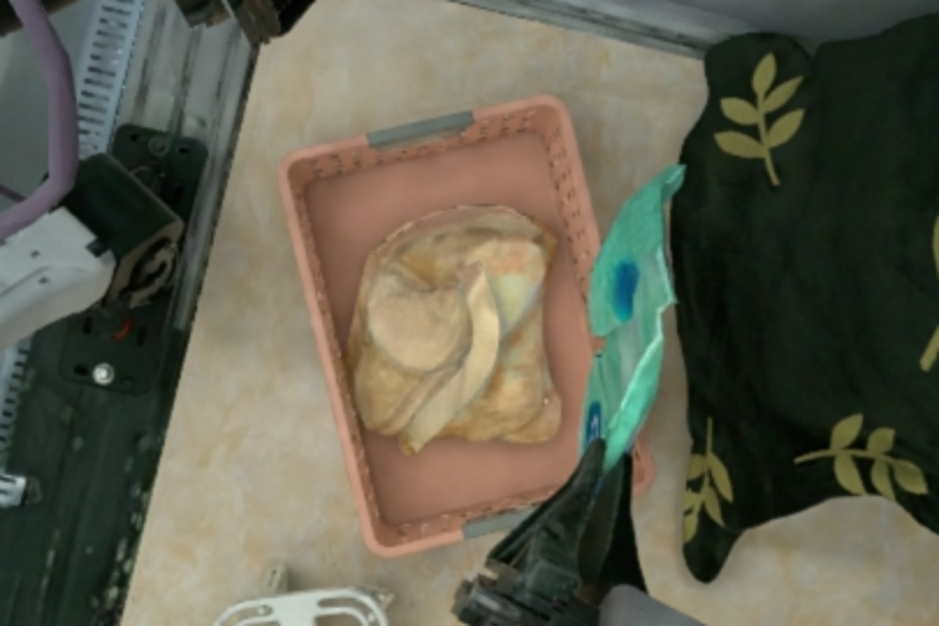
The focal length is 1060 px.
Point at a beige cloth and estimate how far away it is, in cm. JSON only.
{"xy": [471, 323], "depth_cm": 78.8}
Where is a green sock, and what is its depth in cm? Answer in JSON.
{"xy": [638, 246], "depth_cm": 53.0}
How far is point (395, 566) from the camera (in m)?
0.823
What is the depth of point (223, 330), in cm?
81.8
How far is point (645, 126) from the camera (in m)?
0.846
